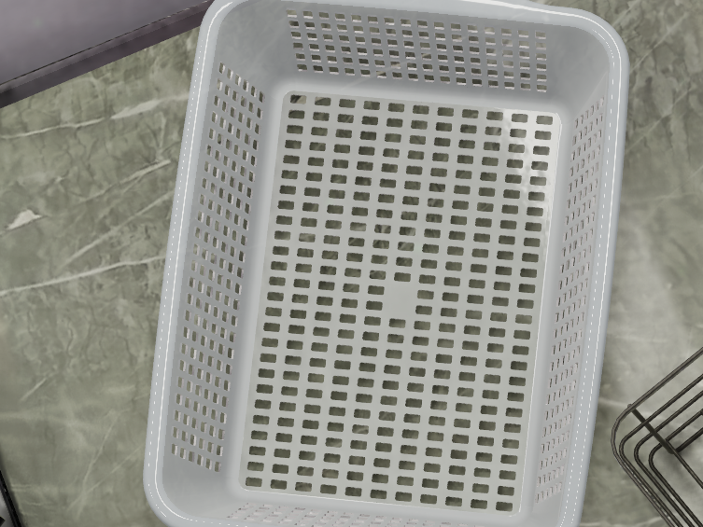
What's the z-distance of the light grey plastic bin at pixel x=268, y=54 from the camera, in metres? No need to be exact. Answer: approximately 2.4 m
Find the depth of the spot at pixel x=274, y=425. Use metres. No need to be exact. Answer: approximately 2.4 m
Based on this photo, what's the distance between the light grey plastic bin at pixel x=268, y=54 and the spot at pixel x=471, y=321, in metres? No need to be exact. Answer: approximately 0.2 m
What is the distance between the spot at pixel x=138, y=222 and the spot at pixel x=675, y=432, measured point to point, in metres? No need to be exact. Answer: approximately 0.4 m
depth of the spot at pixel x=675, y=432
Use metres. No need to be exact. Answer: approximately 2.3 m
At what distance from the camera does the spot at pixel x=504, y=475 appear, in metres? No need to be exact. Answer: approximately 2.4 m
